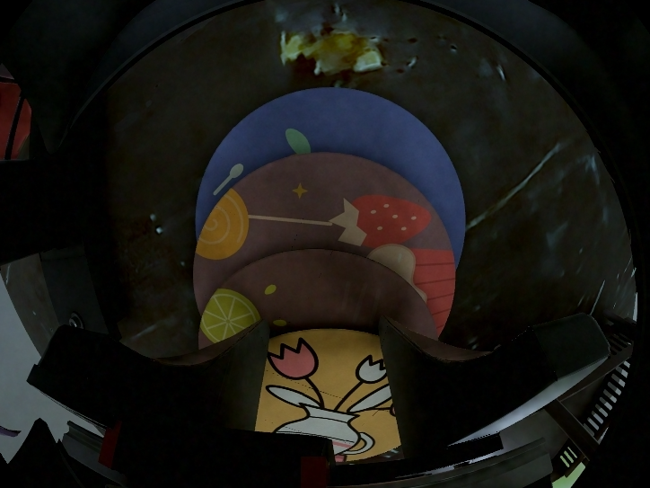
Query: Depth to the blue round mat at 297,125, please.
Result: 13.1 cm
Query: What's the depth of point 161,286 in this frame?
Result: 15.5 cm
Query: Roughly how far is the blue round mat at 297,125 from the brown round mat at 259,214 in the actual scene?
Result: 5.2 cm
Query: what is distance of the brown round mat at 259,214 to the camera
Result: 13.8 cm
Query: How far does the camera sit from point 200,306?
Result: 15.0 cm
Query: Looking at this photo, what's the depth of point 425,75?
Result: 12.7 cm
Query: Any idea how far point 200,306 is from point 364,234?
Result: 10.8 cm
